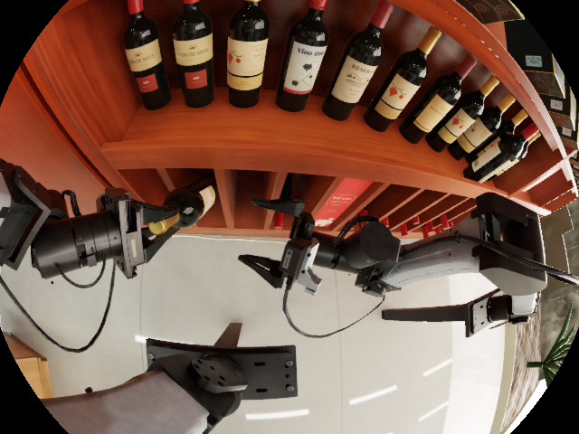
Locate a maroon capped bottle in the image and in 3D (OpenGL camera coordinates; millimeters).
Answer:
[428,108], at (327, 255, -384)

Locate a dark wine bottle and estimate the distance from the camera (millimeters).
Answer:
(241, 61), 304 millimeters

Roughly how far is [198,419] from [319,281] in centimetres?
21.3

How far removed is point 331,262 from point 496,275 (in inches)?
9.49

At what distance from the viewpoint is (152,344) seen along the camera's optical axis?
8.24 inches

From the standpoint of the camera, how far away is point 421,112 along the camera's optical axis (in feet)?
1.331

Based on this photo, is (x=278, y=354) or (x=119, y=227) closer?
(x=119, y=227)

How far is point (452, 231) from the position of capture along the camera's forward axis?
206 mm

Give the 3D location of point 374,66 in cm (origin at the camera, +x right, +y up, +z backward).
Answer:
(16.3, 28.6, -31.3)

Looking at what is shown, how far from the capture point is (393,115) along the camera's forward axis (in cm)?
41.4

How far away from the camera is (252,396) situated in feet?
0.675

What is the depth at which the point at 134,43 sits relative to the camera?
0.214 metres

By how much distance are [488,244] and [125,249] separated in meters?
0.375

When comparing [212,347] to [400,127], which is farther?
[400,127]

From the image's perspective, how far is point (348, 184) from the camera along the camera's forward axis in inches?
19.12

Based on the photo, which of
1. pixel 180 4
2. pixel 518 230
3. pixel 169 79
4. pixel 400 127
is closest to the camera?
pixel 518 230

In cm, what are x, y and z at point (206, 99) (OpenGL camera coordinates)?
(-17.7, 25.2, -38.4)

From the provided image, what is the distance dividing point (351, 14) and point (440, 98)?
26.4 centimetres

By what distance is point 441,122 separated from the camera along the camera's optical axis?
0.444 meters
